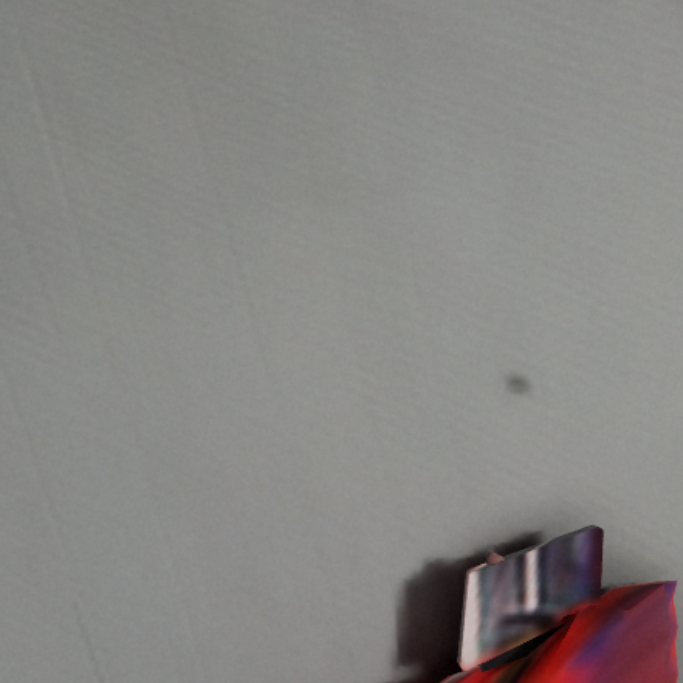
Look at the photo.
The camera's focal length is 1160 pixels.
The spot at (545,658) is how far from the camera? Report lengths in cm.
16.9 centimeters
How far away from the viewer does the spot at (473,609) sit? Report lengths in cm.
17.5 centimeters
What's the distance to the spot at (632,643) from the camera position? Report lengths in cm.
17.5 centimeters
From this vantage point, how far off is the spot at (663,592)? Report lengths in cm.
18.1 centimeters
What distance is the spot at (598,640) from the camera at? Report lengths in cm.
17.1 centimeters
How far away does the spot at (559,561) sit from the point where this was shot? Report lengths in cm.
17.6 centimeters
